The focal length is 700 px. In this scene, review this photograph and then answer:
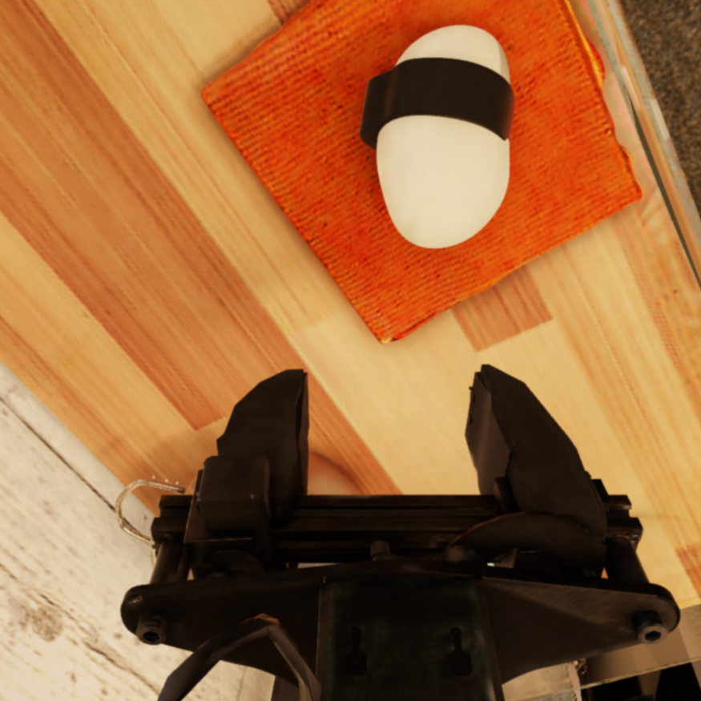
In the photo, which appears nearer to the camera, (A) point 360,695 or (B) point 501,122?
(A) point 360,695

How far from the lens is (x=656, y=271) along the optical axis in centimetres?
23.3

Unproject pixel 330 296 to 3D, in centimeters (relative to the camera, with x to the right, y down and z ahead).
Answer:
(-0.7, -1.9, 24.9)

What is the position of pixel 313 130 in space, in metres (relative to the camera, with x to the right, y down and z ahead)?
(-0.011, -0.066, 0.210)

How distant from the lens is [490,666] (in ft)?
0.344

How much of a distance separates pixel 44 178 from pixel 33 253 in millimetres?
30

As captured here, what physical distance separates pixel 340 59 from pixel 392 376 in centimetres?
11.5

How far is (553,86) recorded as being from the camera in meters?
0.198

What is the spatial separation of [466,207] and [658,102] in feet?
2.056

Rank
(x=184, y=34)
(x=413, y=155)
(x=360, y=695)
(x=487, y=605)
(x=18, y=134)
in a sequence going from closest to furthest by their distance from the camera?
(x=360, y=695) < (x=487, y=605) < (x=413, y=155) < (x=184, y=34) < (x=18, y=134)

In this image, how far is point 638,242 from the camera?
22.8 cm

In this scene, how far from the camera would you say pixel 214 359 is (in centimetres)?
26.7

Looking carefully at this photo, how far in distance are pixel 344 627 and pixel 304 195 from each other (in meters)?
0.146

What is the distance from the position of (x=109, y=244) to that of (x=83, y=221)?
11 mm

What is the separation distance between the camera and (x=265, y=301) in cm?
25.2

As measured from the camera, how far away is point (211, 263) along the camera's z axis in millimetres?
246

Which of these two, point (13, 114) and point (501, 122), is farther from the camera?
point (13, 114)

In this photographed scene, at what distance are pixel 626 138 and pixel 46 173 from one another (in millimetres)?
185

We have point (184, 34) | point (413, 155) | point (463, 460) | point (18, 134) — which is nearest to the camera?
point (413, 155)

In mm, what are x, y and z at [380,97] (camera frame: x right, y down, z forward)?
(8, -64, 178)

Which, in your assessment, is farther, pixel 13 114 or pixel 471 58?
pixel 13 114

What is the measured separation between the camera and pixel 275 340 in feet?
0.855

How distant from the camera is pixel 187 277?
24.9 centimetres
